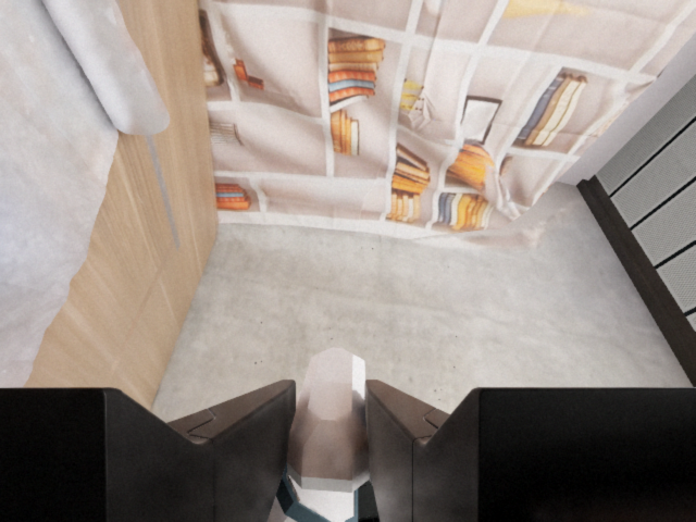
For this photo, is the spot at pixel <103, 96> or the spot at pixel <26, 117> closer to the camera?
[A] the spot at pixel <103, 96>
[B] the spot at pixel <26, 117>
B
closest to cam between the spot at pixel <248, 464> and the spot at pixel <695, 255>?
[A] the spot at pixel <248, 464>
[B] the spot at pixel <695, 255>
A
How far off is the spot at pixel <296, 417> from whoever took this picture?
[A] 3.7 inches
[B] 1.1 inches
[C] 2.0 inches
A
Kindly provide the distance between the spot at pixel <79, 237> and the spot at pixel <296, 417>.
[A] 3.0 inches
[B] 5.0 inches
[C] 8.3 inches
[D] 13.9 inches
D
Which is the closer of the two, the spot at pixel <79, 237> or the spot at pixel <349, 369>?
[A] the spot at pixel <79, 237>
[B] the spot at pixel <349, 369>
B
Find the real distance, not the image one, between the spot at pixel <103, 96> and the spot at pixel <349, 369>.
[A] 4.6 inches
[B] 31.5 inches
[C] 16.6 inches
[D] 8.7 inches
C
